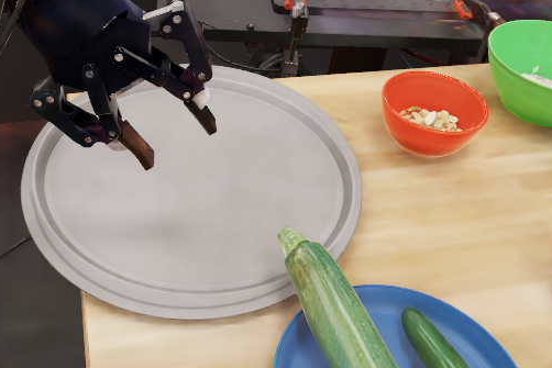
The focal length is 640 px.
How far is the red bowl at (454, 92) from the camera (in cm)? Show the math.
Physical size ≈ 10.6 cm
Edges: (382, 114), (489, 114)
Size in the image = 489 − 382 = 107 px
Distance from the camera = focal length × physical size / size in the image = 640 × 10.6 / 107 = 63.4 cm
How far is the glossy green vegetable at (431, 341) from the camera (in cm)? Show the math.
Physical size ≈ 2.5 cm
Edges: (416, 355), (441, 334)
Size in the image = √((441 − 416)² + (355 − 334)²) = 33 px
Distance from the camera = focal length × physical size / size in the image = 640 × 2.5 / 33 = 48.5 cm
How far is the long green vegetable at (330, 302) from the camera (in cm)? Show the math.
Physical size ≈ 4.1 cm
Edges: (305, 317), (353, 290)
Size in the image = √((353 − 305)² + (317 − 290)²) = 55 px
Distance from the camera = focal length × physical size / size in the image = 640 × 4.1 / 55 = 47.7 cm
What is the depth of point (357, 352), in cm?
44.3
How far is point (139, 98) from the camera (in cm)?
72.6
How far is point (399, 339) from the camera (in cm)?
50.7
